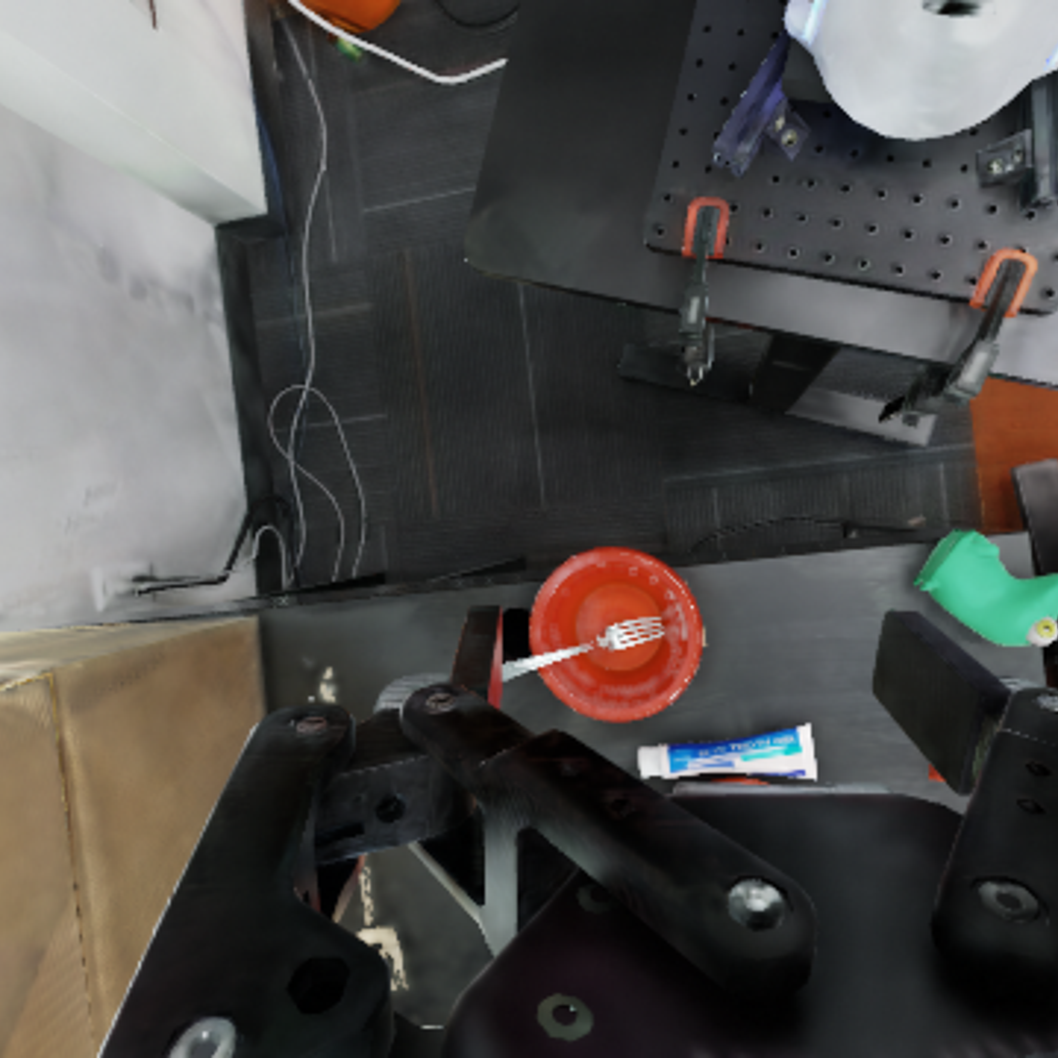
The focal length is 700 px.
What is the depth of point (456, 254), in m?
1.540
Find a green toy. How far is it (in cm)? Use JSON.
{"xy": [983, 586], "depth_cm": 63.3}
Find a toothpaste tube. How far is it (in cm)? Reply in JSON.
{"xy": [800, 750], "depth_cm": 69.8}
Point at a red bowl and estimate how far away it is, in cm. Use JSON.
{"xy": [656, 668], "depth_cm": 72.5}
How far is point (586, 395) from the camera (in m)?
1.496
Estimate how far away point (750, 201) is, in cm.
52.4
